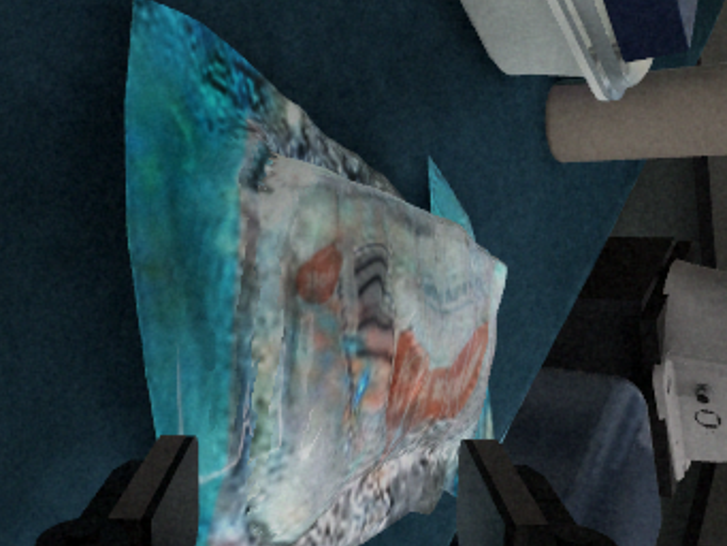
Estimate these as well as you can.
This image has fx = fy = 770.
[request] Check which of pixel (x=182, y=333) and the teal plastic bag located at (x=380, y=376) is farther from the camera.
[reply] Seen from the camera, of pixel (x=182, y=333) and the teal plastic bag located at (x=380, y=376) the further one is the teal plastic bag located at (x=380, y=376).
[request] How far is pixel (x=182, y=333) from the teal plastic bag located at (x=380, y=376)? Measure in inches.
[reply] Pixel (x=182, y=333) and the teal plastic bag located at (x=380, y=376) are 2.7 in apart.
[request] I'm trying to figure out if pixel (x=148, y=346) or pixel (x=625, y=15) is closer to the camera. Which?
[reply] Between pixel (x=148, y=346) and pixel (x=625, y=15), the one more in the foreground is pixel (x=148, y=346).
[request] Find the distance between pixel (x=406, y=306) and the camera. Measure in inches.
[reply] The range from the camera to pixel (x=406, y=306) is 9.9 in.
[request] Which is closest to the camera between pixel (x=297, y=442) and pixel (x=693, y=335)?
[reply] Checking pixel (x=297, y=442) against pixel (x=693, y=335), the one with less depth is pixel (x=297, y=442).
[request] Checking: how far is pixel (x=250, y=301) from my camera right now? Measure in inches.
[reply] The z-distance from the camera to pixel (x=250, y=301) is 8.2 in.
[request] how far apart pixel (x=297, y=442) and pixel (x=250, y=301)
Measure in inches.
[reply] The estimated distance from pixel (x=250, y=301) to pixel (x=297, y=442) is 1.7 in.
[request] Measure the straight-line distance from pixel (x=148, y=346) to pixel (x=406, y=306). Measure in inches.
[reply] The direct distance between pixel (x=148, y=346) and pixel (x=406, y=306) works out to 3.6 in.
